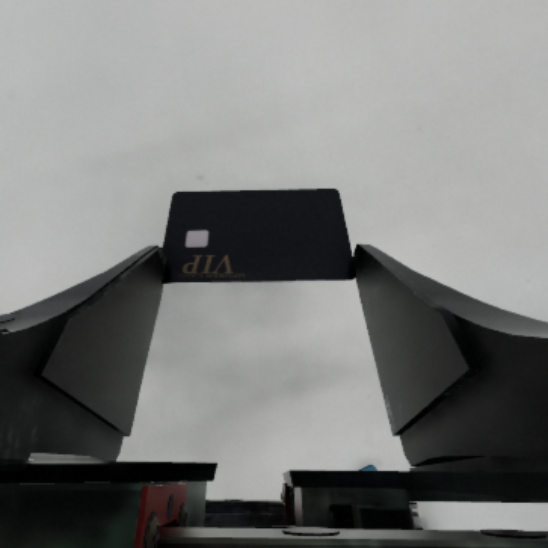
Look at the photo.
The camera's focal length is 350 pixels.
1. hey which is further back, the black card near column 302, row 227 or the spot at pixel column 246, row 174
the spot at pixel column 246, row 174
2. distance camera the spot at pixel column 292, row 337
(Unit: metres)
0.256 m
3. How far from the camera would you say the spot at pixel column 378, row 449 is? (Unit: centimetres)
25.2 cm
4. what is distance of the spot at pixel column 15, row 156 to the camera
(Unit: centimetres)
26.4 cm
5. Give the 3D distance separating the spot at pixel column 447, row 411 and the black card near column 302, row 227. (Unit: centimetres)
9.7 cm
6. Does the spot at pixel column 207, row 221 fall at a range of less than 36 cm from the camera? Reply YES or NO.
YES
